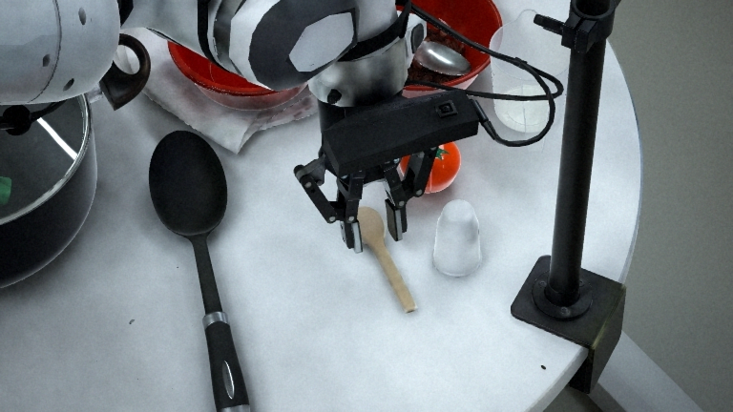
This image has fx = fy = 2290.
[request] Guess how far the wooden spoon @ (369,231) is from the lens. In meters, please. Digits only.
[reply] 2.14
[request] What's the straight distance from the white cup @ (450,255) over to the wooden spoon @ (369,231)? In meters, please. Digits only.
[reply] 0.09
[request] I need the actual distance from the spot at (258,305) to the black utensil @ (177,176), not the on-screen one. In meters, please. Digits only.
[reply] 0.16
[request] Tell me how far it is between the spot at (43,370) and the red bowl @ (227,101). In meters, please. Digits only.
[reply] 0.33
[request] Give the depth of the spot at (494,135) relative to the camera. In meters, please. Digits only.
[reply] 1.94
